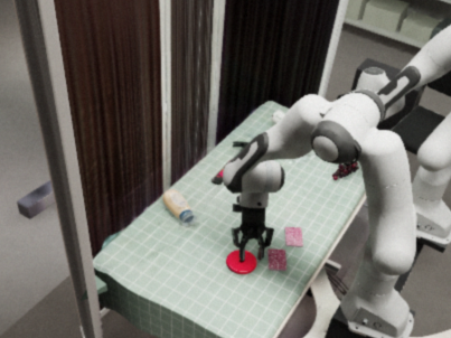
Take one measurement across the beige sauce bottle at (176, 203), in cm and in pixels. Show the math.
Physical size ~ 15.1 cm
Edges: (166, 191), (193, 223)
Size in pixels = sqrt((193 - 166)**2 + (223 - 191)**2) = 42 px
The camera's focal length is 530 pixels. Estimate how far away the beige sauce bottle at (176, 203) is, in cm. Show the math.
Distance = focal length * physical size / size in pixels = 530 * 15.1 / 42 = 190.5 cm
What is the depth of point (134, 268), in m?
1.624
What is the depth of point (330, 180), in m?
2.058
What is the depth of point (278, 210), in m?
1.896
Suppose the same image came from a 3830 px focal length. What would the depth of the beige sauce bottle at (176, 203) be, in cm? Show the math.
Distance = focal length * physical size / size in pixels = 3830 * 15.1 / 42 = 1377.0 cm
